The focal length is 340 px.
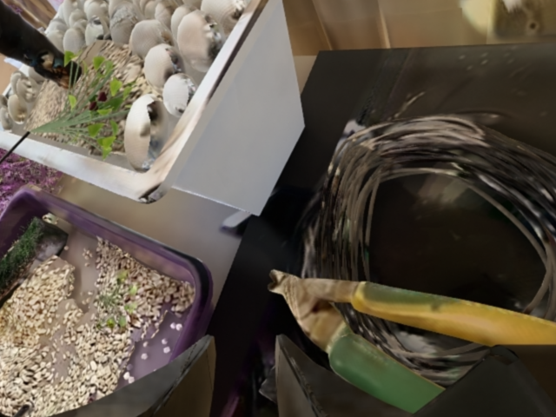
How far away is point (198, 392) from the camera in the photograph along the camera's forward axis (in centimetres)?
9.1

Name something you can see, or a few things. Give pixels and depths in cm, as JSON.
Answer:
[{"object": "green sprig", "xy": [92, 97], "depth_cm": 18.4}]

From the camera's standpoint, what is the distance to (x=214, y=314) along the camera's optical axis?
233mm

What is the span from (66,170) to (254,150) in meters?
0.104

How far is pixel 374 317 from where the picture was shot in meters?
0.182

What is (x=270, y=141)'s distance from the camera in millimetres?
225

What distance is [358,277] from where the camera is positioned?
0.201 m

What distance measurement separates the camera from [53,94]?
0.221m

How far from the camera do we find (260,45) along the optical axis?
177mm

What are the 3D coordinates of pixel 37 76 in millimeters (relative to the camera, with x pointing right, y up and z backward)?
(-189, 103, -258)

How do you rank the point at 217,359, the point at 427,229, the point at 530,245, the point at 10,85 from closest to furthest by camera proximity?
the point at 530,245 < the point at 427,229 < the point at 217,359 < the point at 10,85

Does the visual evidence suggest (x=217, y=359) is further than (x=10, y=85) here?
No

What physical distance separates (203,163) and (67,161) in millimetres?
73

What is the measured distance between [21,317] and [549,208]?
40.1 cm

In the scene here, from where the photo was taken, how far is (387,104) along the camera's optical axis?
0.784 feet

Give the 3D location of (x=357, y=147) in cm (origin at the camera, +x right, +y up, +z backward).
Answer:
(4.9, 3.8, -21.9)

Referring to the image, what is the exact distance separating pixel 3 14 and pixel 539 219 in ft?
0.921

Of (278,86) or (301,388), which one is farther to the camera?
(278,86)
